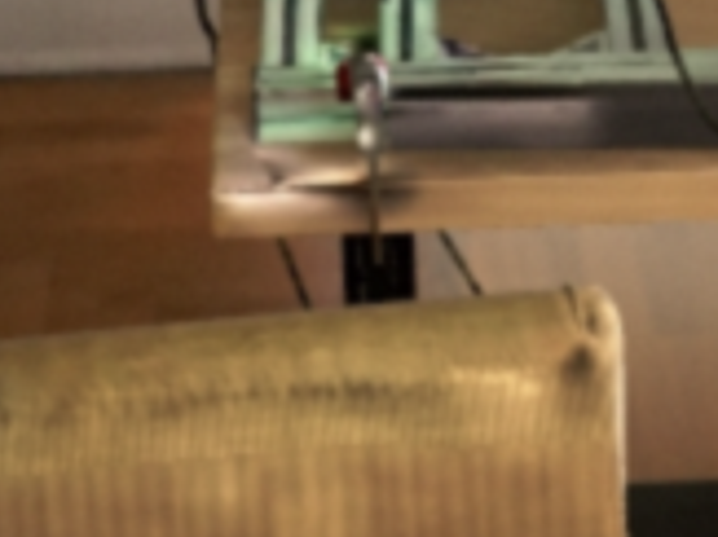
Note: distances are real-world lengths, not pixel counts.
- line length pixel 618,503 to pixel 680,380: 1.40 metres
- distance camera to pixel 477,257: 3.80 metres
- pixel 618,503 depth estimate: 2.20 metres
- pixel 482,37 depth from viewpoint: 2.59 metres
- pixel 385,455 range from camera: 2.17 metres
- pixel 680,380 distance from viewpoint: 3.58 metres
- pixel 270,503–pixel 482,37 distance: 0.52 metres
- depth to pixel 90,486: 2.17 metres
